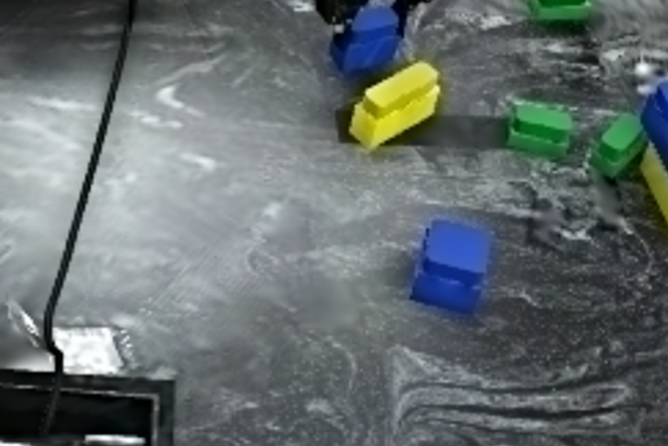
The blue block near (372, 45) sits 243 cm from the camera.
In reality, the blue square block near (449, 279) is 6 cm wide.
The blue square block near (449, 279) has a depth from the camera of 221 cm.
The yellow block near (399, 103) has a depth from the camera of 236 cm.
